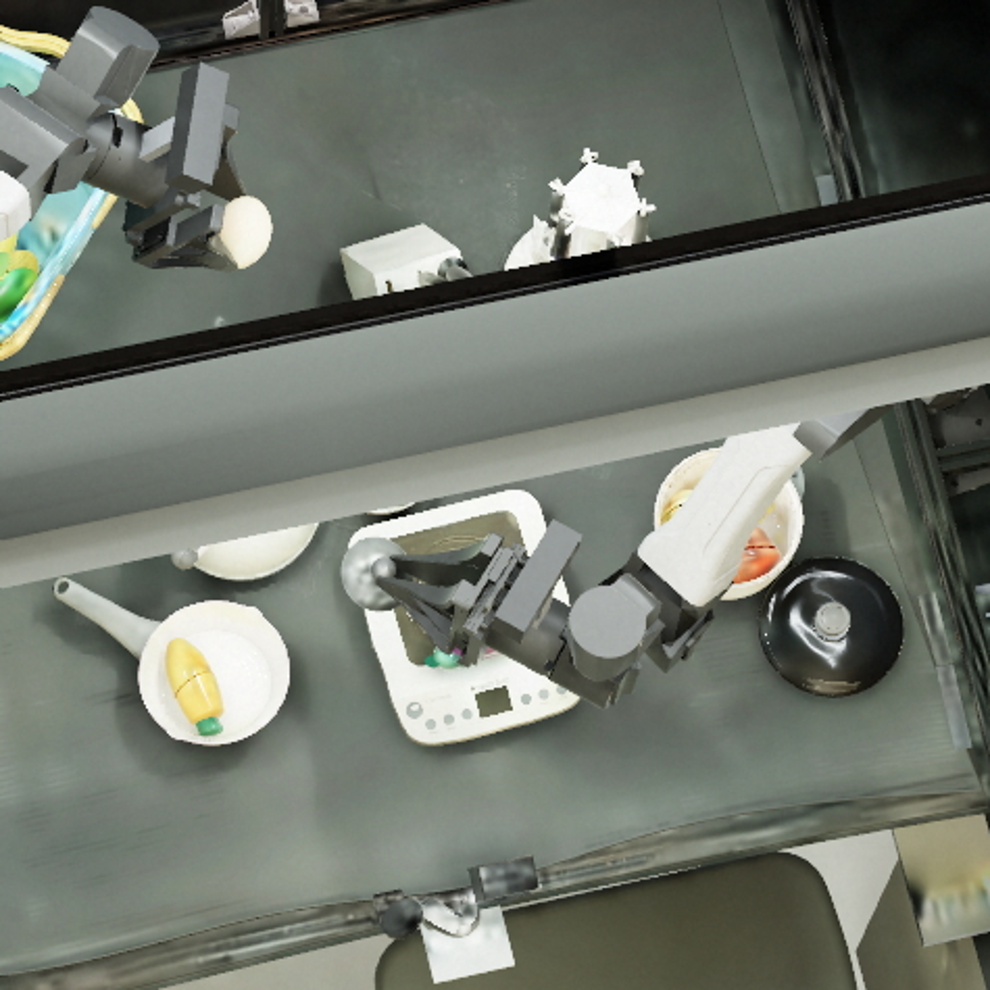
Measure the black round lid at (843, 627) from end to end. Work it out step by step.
Real size ≈ 11.6 cm
Edges: (758, 627), (904, 627)
Size in the image = 904 − 758 = 146 px
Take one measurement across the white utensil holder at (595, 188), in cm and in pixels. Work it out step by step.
Real size ≈ 5.4 cm
Edges: (569, 208), (637, 197)
Size in the image = √((637 − 569)² + (208 − 197)²) = 69 px
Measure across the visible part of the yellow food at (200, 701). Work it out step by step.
Real size ≈ 4.9 cm
Edges: (192, 677), (212, 737)
Size in the image = √((212 − 192)² + (737 − 677)²) = 63 px
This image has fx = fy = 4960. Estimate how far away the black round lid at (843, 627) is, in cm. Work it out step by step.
Depth = focal length × real size ÷ size in the image = 4960 × 11.6 ÷ 146 = 394.1 cm
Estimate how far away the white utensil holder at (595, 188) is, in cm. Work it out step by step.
Depth = focal length × real size ÷ size in the image = 4960 × 5.4 ÷ 69 = 388.2 cm
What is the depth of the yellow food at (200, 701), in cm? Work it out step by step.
Depth = focal length × real size ÷ size in the image = 4960 × 4.9 ÷ 63 = 385.8 cm
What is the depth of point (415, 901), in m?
3.816
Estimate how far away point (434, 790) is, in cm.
387.6
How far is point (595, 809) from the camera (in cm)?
388.2
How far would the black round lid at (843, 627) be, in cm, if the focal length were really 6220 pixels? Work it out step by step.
Depth = focal length × real size ÷ size in the image = 6220 × 11.6 ÷ 146 = 494.2 cm
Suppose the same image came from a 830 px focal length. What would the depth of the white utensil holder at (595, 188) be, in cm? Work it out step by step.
Depth = focal length × real size ÷ size in the image = 830 × 5.4 ÷ 69 = 65.0 cm
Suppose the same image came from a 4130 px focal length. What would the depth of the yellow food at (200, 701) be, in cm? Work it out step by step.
Depth = focal length × real size ÷ size in the image = 4130 × 4.9 ÷ 63 = 321.2 cm
